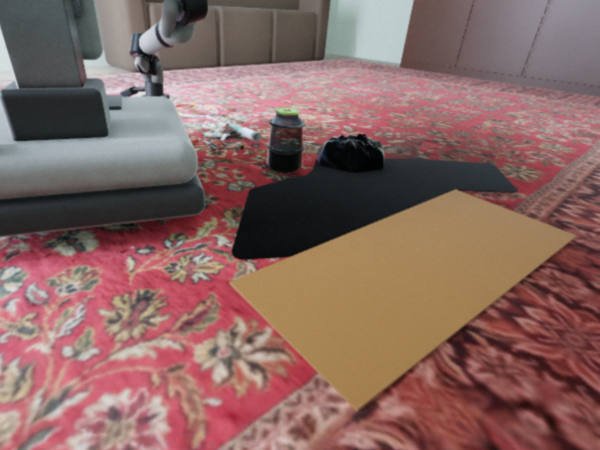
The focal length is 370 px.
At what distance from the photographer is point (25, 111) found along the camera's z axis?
60.1 cm

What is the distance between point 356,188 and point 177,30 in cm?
60.5

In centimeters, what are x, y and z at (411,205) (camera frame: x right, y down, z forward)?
(28.8, -5.1, 97.9)

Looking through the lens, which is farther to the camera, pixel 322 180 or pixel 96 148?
pixel 322 180

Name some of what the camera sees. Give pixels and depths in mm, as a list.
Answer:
- black sheet (326, 194): 998 mm
- jar (287, 161): 1099 mm
- black plastic bag (348, 148): 1150 mm

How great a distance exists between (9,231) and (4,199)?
58 mm

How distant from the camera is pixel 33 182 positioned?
596 mm

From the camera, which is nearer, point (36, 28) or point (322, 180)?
point (36, 28)

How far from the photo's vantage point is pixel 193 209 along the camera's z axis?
0.73m

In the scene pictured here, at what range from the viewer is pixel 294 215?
880 millimetres

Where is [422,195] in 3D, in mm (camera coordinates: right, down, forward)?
(335, -81, 1041)

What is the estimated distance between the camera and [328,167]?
117.4cm

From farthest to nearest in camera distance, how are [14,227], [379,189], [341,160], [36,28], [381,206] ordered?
[341,160] → [379,189] → [381,206] → [14,227] → [36,28]

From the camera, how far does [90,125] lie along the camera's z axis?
65.1 centimetres

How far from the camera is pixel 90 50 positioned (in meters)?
0.72

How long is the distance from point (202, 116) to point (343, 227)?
1.04 meters

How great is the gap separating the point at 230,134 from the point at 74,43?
2.600ft

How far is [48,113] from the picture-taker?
616mm
